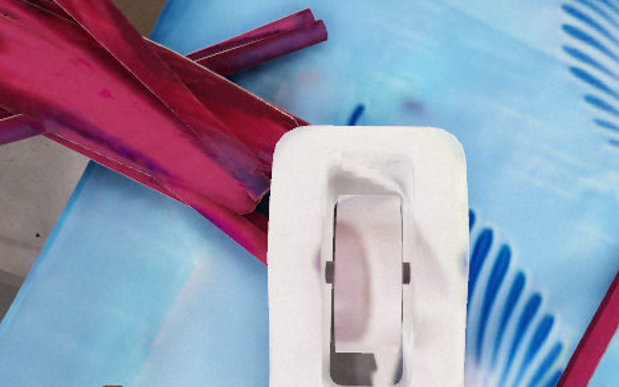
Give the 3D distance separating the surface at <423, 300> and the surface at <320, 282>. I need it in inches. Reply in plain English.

The distance of the surface at <423, 300> from the surface at <320, 282> is about 1.0 in.

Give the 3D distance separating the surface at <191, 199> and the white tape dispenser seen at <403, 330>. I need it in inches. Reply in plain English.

The distance of the surface at <191, 199> from the white tape dispenser seen at <403, 330> is about 2.9 in.

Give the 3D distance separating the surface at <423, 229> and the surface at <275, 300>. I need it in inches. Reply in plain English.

The distance of the surface at <423, 229> from the surface at <275, 300> is about 1.6 in.

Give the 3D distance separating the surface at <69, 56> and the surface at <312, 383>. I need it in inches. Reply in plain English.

The distance of the surface at <69, 56> from the surface at <312, 383> is about 4.8 in.

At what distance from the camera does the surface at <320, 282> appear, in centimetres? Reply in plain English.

The estimated depth of the surface at <320, 282> from the camera is 17.4 cm.

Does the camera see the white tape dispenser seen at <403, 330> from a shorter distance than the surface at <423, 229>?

no

